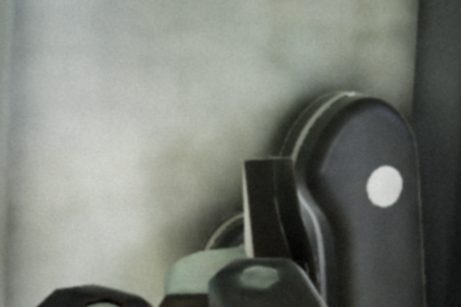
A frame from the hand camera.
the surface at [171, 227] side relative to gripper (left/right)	left
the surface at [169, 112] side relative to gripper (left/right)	left
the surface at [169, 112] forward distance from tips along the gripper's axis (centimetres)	3.3
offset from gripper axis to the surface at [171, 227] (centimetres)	left 3.6; down 1.6
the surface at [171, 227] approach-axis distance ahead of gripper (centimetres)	2.9
